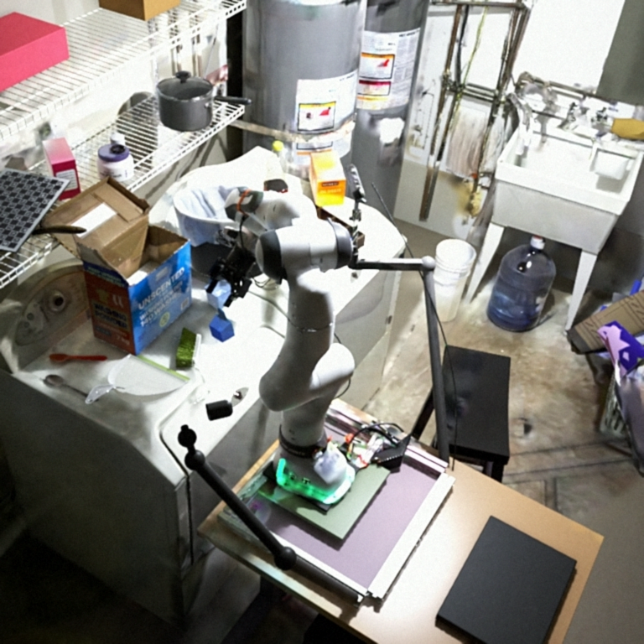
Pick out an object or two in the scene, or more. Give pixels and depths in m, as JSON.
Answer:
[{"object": "clear white dustpan", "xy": [144, 387], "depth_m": 2.125}, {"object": "water jug", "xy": [527, 279], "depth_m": 3.598}, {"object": "yellow box", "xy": [326, 163], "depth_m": 2.898}, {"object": "laptop", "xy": [507, 565], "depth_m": 1.920}]

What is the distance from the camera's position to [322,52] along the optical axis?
2.873 meters

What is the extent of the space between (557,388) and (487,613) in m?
1.890

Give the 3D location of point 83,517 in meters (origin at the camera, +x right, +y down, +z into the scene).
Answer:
(-0.751, 0.616, 2.409)

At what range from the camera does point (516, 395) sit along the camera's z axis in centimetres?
348.1

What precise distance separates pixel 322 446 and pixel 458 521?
0.425 metres

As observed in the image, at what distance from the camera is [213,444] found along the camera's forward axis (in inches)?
82.87

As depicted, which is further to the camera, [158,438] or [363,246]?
[363,246]

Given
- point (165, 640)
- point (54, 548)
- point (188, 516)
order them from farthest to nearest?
1. point (54, 548)
2. point (165, 640)
3. point (188, 516)

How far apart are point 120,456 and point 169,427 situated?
0.498 feet

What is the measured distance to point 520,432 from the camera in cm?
331.5

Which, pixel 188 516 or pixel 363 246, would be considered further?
pixel 363 246

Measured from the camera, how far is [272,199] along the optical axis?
1838 mm

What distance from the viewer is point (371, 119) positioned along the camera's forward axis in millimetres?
3605

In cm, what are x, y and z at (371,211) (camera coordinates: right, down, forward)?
(18.4, -41.3, 287.0)

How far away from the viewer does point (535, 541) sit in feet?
6.500

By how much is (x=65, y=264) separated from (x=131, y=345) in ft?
1.075

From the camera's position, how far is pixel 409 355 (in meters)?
3.623
